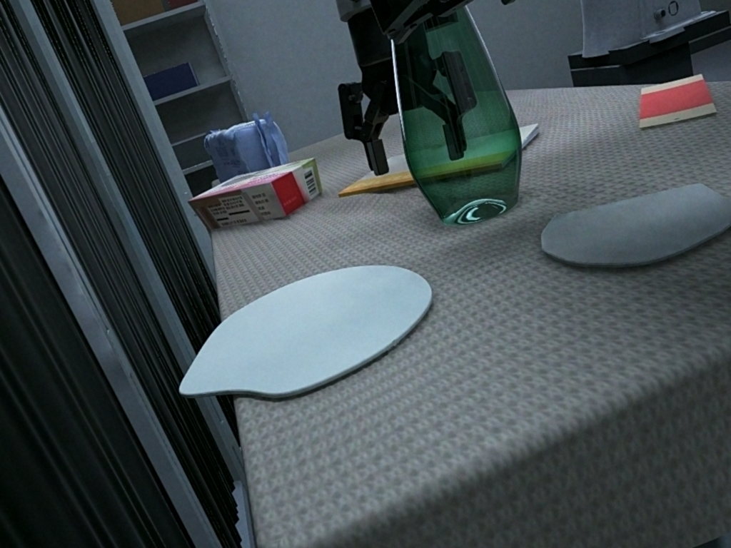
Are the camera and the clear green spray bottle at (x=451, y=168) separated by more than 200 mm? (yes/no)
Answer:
yes
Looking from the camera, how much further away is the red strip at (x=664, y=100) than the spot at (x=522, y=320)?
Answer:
368 mm
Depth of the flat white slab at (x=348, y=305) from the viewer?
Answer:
449 mm
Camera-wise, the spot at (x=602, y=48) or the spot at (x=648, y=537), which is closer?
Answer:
the spot at (x=648, y=537)
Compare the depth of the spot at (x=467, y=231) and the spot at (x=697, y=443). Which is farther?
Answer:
the spot at (x=467, y=231)
